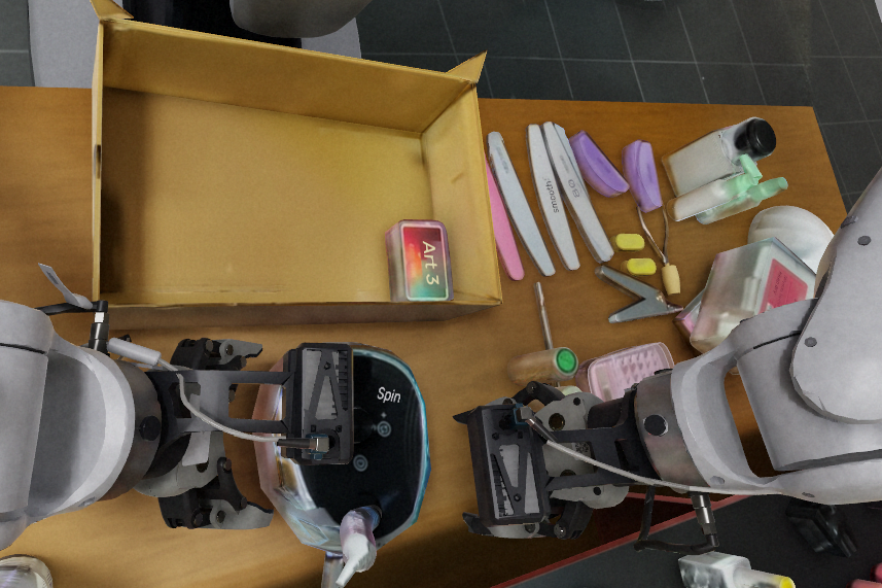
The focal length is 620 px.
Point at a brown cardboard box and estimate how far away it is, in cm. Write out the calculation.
Location: (193, 204)
Edges: (92, 150), (482, 140)
Apparent span = √((482 − 92)² + (150 − 140)²) = 390 px
Real span ≈ 35.9 cm
Distance from the camera = focal length × real span / apparent span = 620 × 35.9 / 390 = 57.1 cm
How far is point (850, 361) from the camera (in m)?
0.30
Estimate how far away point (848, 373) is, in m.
0.30
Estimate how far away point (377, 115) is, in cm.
64.2
